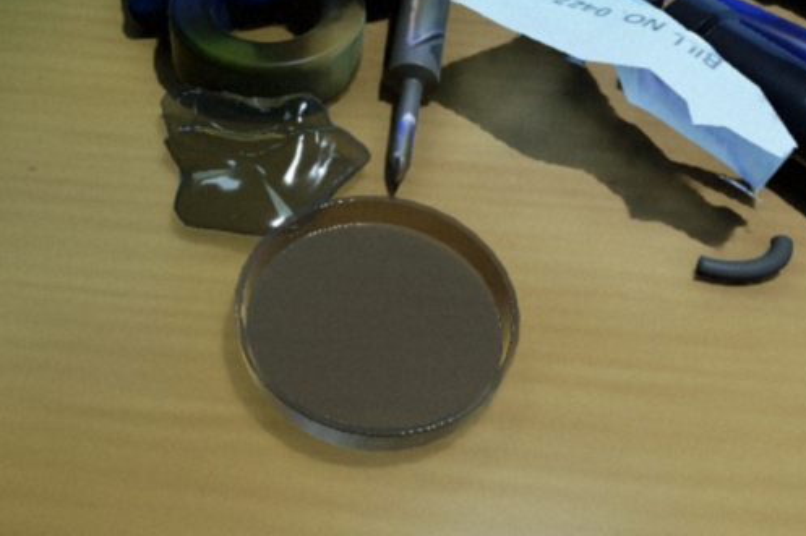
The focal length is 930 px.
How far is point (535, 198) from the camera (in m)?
0.200
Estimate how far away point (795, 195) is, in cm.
20.4
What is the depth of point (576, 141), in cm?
21.3
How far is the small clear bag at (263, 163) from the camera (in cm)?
19.7
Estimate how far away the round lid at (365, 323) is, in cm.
16.6
